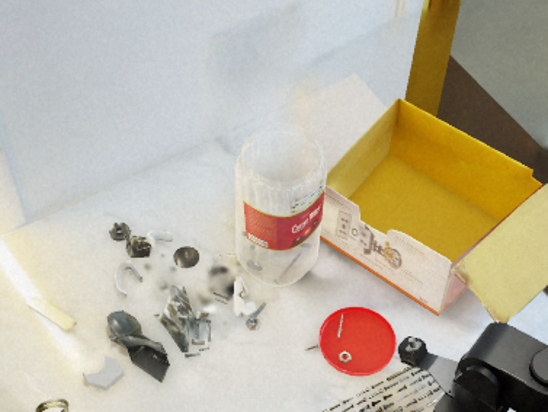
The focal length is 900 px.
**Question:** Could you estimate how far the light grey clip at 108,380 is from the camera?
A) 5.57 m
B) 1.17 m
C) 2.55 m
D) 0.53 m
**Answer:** B)

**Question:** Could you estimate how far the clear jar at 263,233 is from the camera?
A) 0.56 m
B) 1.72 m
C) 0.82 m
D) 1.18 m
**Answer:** D)

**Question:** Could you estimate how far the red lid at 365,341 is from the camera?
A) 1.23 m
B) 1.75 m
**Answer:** A)

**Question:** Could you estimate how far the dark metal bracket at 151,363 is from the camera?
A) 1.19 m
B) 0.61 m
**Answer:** A)

